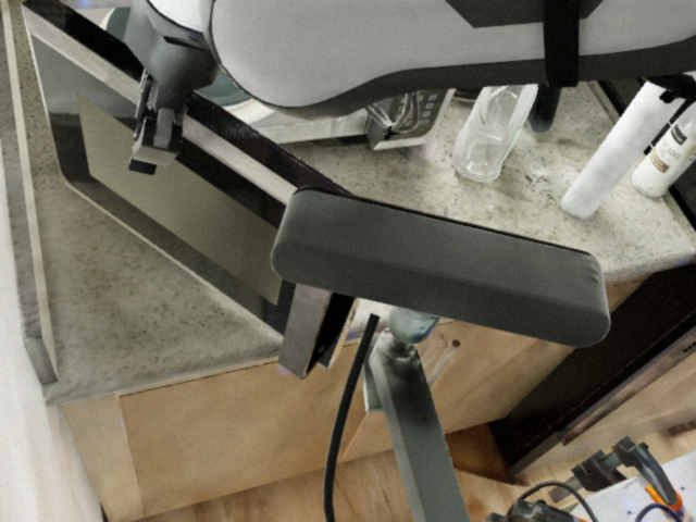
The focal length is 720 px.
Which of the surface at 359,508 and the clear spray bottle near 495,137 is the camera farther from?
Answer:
The surface at 359,508
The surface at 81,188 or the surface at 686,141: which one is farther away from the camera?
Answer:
The surface at 686,141
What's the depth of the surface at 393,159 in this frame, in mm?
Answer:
1001 millimeters
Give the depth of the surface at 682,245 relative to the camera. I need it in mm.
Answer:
1014 millimeters
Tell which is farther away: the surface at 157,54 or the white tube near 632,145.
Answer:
The white tube near 632,145
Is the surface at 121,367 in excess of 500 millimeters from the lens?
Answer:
Yes
